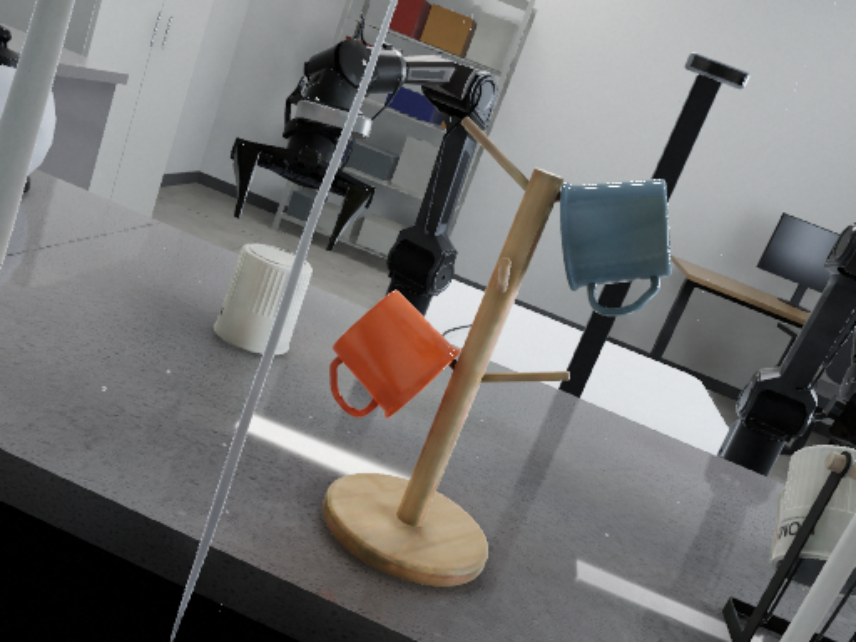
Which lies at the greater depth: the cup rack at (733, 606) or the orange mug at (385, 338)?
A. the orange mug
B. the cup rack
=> B
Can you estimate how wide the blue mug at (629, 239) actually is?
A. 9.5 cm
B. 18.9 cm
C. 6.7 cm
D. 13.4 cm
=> C
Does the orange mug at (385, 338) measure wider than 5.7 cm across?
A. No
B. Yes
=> B
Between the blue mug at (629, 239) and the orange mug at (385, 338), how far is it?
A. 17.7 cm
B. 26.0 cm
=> A
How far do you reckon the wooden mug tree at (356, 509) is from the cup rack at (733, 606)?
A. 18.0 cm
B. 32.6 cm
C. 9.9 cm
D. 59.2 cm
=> B
